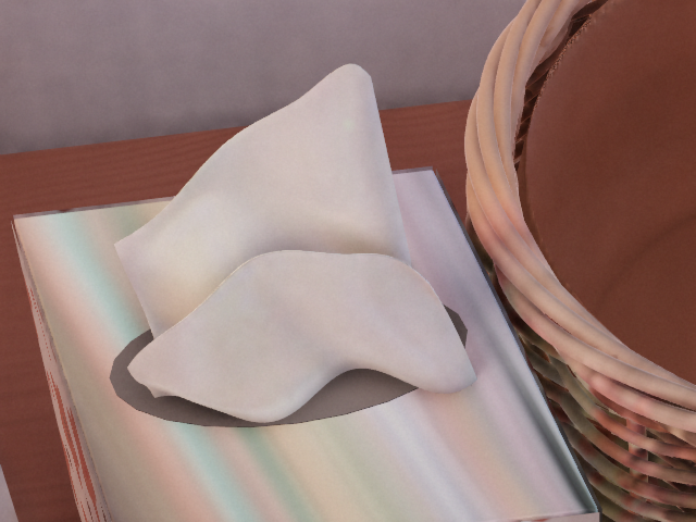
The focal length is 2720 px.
Distance from camera: which is greater, pixel column 264, row 477 or pixel column 619, row 212?
[A] pixel column 264, row 477
[B] pixel column 619, row 212
=> B
Is the white tissue at column 268, row 223 less than 38 centimeters from the camera?
[A] No
[B] Yes
=> A
How far from the camera would you say pixel column 389, row 249 is?
[A] 58.0 centimeters
[B] 41.0 centimeters
=> A
